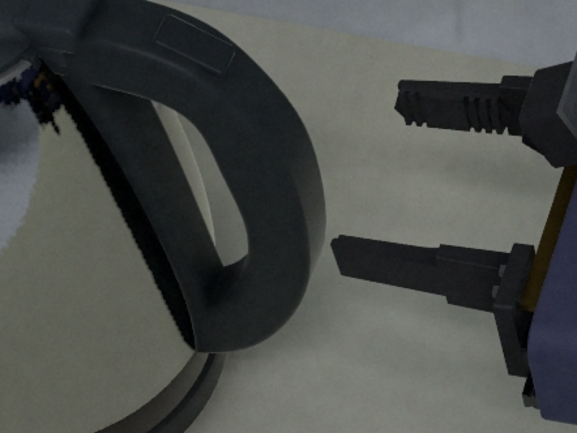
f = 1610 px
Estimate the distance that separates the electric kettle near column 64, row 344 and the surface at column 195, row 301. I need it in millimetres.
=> 60 millimetres.
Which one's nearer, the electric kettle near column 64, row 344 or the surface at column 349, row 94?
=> The electric kettle near column 64, row 344.
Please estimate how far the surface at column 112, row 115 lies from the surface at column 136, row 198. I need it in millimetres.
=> 43 millimetres.
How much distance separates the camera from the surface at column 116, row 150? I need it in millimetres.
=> 573 millimetres.
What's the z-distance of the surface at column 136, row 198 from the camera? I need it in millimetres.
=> 592 millimetres.
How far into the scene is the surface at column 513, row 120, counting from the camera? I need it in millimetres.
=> 560 millimetres.
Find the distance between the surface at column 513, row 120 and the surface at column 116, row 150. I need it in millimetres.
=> 140 millimetres.
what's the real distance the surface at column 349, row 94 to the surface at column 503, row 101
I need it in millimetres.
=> 265 millimetres.
